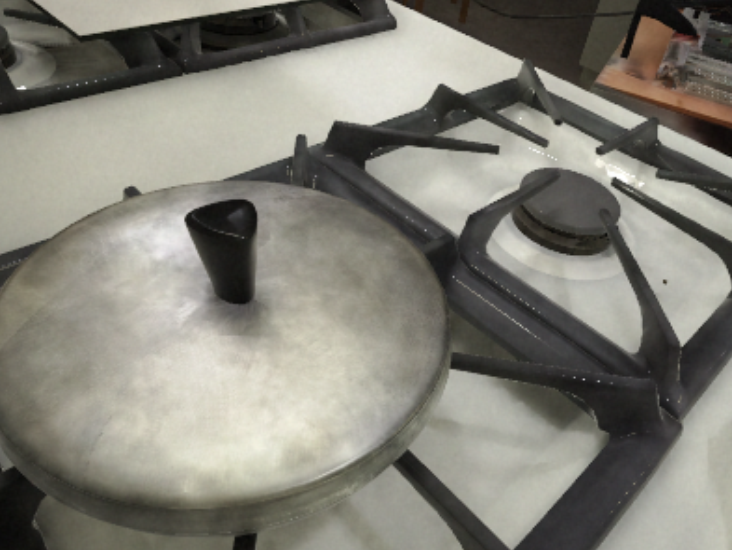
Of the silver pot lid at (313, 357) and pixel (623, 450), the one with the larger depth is pixel (623, 450).
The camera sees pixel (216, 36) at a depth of 22.1 inches.
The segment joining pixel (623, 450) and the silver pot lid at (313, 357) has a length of 5.2 inches.
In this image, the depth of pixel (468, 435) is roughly 10.5 inches.
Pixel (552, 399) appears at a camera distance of 11.3 inches.
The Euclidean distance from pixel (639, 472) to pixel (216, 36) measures 20.3 inches.
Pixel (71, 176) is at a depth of 13.7 inches.
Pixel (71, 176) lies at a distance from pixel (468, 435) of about 10.2 inches.
